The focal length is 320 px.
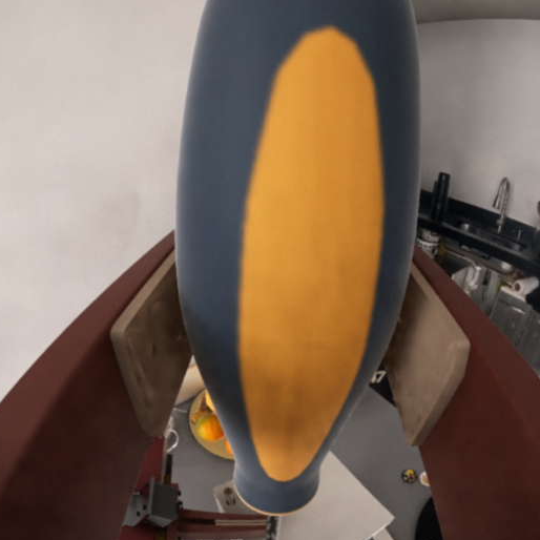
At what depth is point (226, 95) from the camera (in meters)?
0.03

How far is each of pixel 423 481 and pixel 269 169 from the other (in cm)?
79.4

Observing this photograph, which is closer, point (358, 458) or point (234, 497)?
point (234, 497)

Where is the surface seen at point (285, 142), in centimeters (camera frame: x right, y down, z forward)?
(0.1, -1.2, 2.9)

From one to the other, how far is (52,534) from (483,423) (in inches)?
1.83

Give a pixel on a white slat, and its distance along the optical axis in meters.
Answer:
(383, 536), 0.431 meters

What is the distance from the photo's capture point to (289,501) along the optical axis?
0.07m

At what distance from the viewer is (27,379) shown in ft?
0.08

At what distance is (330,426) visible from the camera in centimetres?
5.0

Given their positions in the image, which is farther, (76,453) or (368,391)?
(368,391)

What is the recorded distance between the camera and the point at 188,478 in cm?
57.8

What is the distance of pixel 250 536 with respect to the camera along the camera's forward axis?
17.3 cm

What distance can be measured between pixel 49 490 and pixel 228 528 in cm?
21.6

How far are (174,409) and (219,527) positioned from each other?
2.180ft

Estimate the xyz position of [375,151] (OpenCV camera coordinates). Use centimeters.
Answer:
(1.1, -1.2, 3.0)

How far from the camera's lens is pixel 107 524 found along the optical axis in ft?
0.09

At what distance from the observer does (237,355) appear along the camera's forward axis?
1.56 inches

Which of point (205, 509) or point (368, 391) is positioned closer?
point (205, 509)
